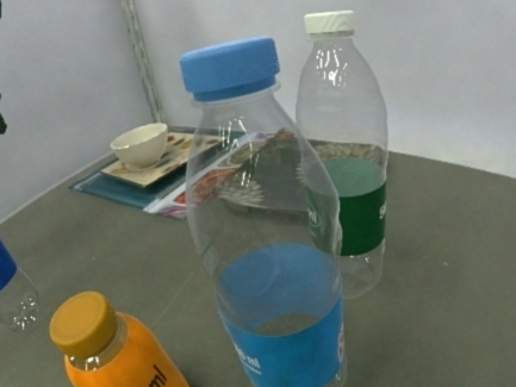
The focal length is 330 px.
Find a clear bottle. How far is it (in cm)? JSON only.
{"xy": [278, 247], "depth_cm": 10.9}
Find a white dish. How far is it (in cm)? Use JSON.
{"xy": [132, 149], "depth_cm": 54.9}
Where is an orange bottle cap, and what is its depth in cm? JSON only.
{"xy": [94, 317], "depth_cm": 15.0}
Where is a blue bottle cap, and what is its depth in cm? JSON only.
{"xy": [243, 57], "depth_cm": 8.8}
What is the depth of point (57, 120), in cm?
69.6
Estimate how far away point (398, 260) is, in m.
0.310
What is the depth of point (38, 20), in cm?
56.0
